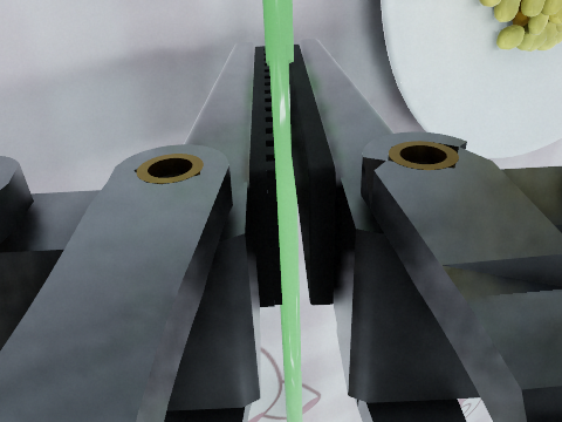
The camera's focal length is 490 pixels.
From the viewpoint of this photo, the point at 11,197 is 4 centimetres away.
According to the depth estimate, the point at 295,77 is 8 centimetres from the camera.
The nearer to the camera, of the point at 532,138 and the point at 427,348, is the point at 427,348.
